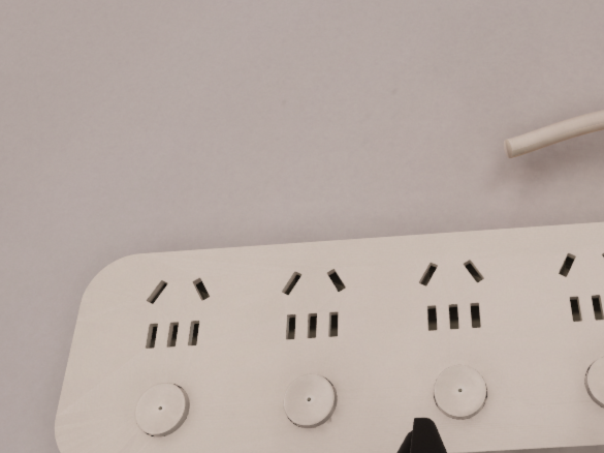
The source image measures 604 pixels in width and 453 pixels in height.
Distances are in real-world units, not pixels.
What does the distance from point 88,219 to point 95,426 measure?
100mm

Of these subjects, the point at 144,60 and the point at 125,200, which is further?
the point at 144,60

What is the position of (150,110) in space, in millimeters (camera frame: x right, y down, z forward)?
(-61, -49, 288)

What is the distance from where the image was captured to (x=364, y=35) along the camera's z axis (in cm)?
28.1

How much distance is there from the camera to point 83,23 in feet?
1.064

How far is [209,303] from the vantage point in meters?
0.199

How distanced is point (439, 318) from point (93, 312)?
0.348 ft

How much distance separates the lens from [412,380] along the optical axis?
171mm

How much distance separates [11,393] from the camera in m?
0.237

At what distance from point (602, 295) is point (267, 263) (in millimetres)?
102

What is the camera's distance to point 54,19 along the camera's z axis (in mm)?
330

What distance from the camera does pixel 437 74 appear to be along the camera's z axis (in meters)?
0.262

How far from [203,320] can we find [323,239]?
59 mm

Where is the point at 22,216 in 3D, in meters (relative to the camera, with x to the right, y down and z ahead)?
(-0.106, -0.003, 0.275)

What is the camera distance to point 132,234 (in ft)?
0.847

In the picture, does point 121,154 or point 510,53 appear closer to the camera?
point 510,53
